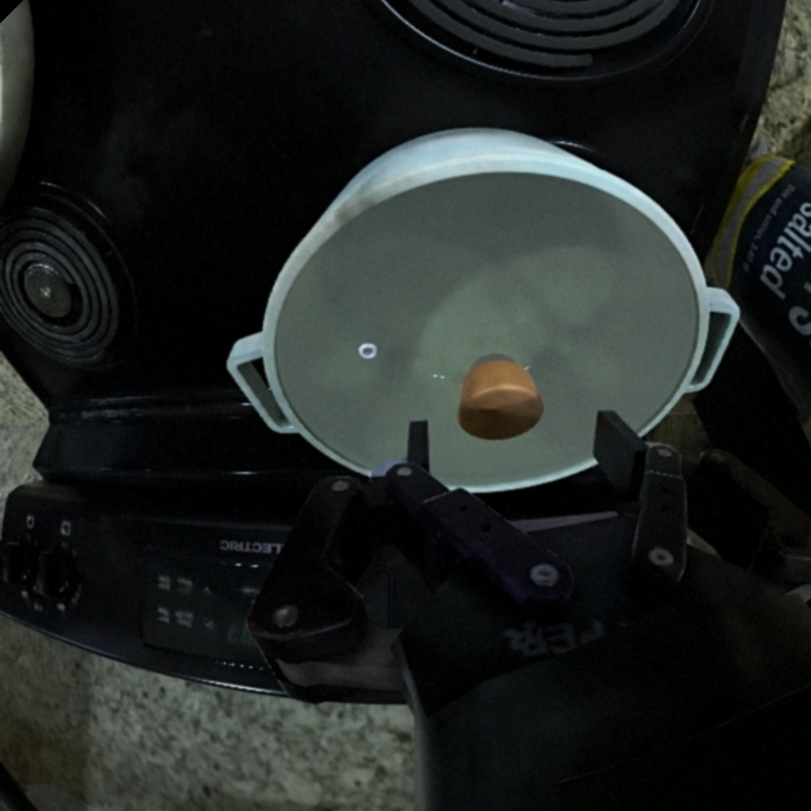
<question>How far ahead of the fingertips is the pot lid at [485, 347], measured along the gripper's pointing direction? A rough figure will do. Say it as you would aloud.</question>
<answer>four centimetres</answer>
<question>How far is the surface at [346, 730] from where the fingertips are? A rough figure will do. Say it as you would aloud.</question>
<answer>thirty-four centimetres</answer>
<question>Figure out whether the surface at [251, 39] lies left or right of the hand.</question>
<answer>left</answer>
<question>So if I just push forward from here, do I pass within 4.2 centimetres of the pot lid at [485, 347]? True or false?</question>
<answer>true</answer>
